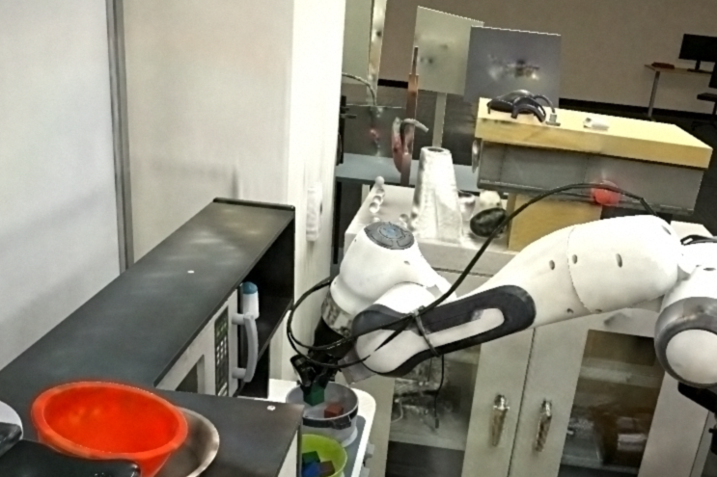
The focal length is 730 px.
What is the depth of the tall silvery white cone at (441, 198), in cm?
165.5
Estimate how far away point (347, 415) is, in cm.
122.3
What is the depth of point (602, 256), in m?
0.818
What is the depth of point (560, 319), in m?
0.882
